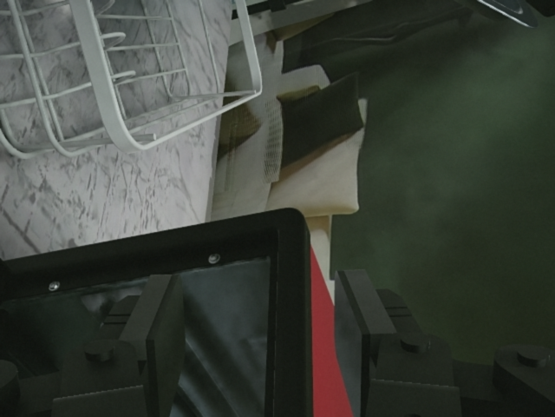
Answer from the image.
Find the distance between the white wire rack at (110, 91) and the spot at (179, 11).
A) 49.6 centimetres
B) 95.5 centimetres
A
Work out how far the spot at (191, 382) is from the camera's viewpoint.
A) 37.3 centimetres
B) 14.2 centimetres
C) 23.0 centimetres
D) 8.8 centimetres
A
Check which of the white wire rack at (110, 91) and the spot at (487, 374) is farther from the camera.
A) the spot at (487, 374)
B) the white wire rack at (110, 91)
B
What's the z-distance of the spot at (179, 11) from the camera?
A) 38.8 centimetres
B) 81.1 centimetres
B
